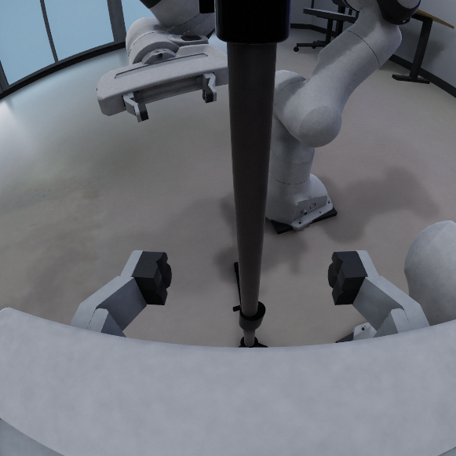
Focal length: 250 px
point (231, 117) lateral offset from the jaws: left 0.008 m
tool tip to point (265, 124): 0.061 m
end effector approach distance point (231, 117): 0.036 m
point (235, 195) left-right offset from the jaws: left 0.009 m
